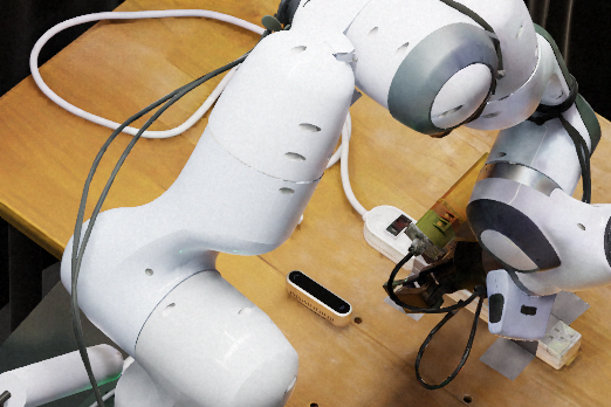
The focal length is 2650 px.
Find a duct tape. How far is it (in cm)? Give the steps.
Location: (500, 357)
Endpoints: (497, 339), (526, 366)
Apparent size = sqrt((526 - 497)^2 + (366 - 339)^2) = 40 px
Real size: about 4.8 cm
Depth = focal length * real size / apparent size = 2650 * 4.8 / 40 = 318.0 cm
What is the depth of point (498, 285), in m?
2.76
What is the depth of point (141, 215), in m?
2.37
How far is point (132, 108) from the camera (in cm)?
314.8
